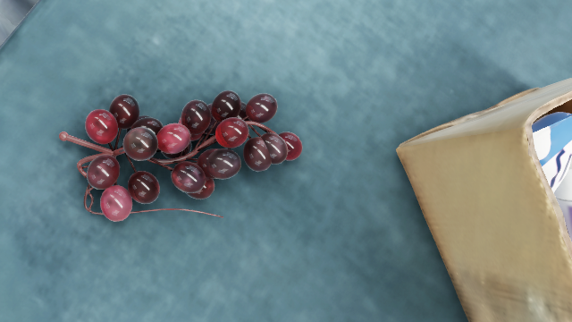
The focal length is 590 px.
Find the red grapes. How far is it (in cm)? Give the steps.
Location: (235, 115)
Edges: (80, 159), (302, 151)
Size in pixels = sqrt((302 - 80)^2 + (159 - 151)^2) = 222 px
True size ≈ 14.3 cm
Depth = focal length * true size / size in pixels = 590 * 14.3 / 222 = 38.0 cm
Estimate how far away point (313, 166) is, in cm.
42.4
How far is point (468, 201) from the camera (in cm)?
37.1
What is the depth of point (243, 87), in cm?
41.6
